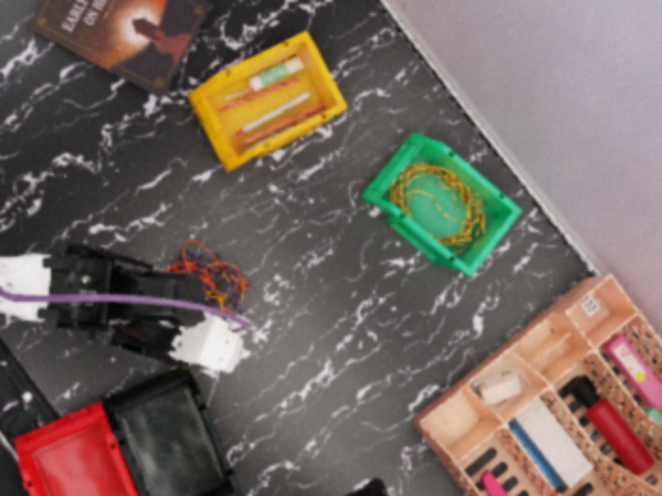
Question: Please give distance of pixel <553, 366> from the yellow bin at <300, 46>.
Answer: 0.57 meters

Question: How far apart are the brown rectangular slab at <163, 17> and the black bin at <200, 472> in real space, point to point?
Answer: 0.62 meters

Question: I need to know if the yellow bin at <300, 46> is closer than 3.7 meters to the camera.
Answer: yep

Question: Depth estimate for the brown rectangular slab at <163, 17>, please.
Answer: 1.49 meters

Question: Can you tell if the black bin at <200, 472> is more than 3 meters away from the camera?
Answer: nope

